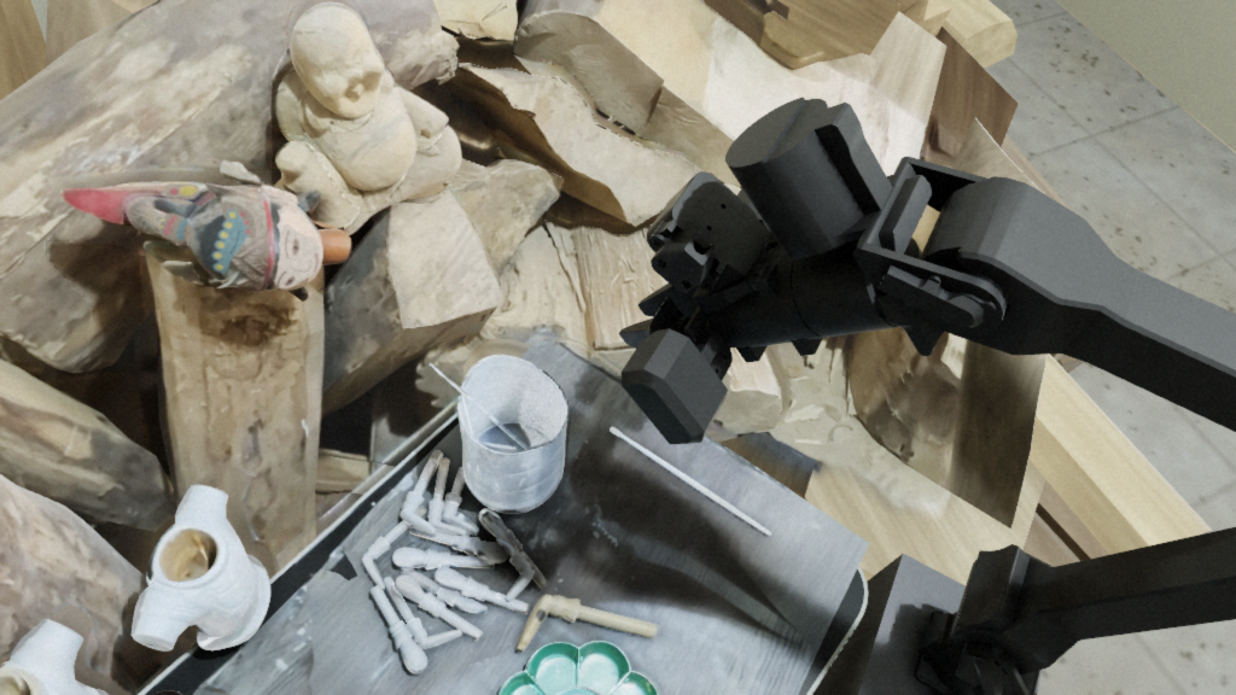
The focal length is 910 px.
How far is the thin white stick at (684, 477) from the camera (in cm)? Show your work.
Real size ≈ 16.8 cm
Edge pixels: (610, 428), (771, 535)
Size in the image = √((771 − 610)² + (535 − 428)²) = 193 px
Distance from the camera = focal length × real size / size in the image = 910 × 16.8 / 193 = 79.2 cm
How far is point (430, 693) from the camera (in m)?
0.681
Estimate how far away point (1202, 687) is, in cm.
149.3
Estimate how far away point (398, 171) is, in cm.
73.8
